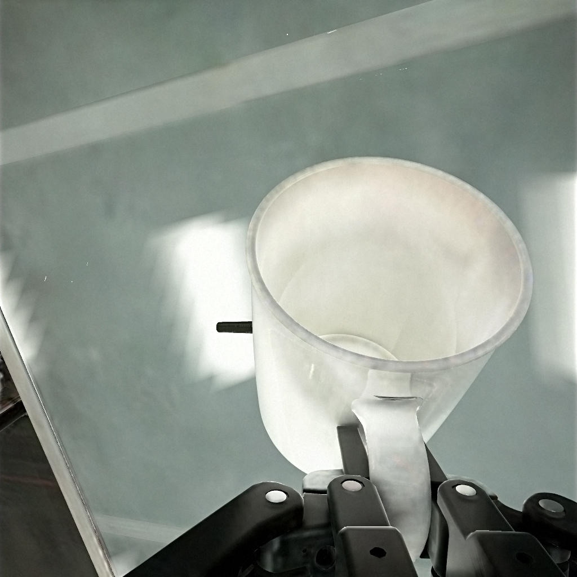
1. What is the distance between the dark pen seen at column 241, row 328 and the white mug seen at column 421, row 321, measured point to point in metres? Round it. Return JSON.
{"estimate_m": 0.16}
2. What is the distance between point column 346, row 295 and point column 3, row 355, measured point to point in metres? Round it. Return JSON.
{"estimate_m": 0.40}
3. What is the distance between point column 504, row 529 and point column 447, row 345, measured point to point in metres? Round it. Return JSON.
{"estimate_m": 0.11}
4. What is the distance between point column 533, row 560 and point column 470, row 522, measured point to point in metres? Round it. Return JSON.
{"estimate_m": 0.02}
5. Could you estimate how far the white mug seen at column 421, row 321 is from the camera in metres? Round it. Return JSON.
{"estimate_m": 0.22}
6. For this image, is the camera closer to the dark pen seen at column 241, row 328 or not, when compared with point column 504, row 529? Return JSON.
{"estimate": false}
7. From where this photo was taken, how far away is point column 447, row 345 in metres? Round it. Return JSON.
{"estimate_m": 0.21}
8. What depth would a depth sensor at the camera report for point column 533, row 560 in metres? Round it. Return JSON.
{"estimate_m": 0.09}
